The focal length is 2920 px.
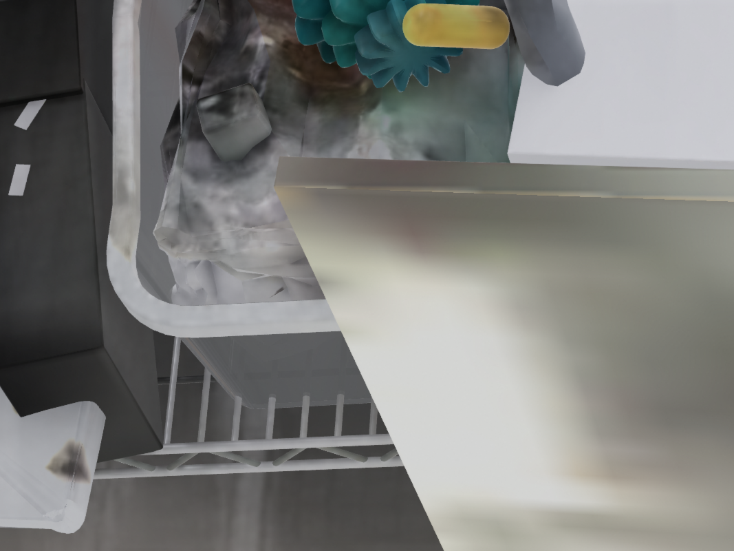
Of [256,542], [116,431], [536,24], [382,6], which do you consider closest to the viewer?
[536,24]

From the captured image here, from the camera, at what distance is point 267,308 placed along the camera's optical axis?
153.3 cm

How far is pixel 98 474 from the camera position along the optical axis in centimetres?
169.1

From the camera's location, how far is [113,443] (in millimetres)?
1645

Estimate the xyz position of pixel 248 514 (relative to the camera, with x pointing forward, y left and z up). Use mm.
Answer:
(1797, 73, -147)

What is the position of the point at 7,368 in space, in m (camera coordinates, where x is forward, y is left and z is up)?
(1.567, 0.193, -0.050)

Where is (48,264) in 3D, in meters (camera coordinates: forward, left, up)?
(1.593, 0.174, 0.006)

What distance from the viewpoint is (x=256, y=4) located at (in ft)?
5.39

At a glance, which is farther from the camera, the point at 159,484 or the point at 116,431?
the point at 159,484

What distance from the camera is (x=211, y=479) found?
181.5 centimetres

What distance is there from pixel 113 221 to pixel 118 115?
0.07 meters

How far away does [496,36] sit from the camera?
1.50 m

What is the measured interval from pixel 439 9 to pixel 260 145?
159 millimetres

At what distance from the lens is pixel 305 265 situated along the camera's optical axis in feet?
5.16

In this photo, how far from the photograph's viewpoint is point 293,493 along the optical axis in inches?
70.75

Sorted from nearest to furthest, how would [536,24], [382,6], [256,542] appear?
[536,24]
[382,6]
[256,542]

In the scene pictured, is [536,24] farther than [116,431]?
No

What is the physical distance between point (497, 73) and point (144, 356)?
0.26 meters

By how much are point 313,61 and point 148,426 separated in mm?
224

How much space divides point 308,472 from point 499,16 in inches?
16.06

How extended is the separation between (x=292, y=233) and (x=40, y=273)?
0.469 feet

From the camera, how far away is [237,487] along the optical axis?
71.19 inches
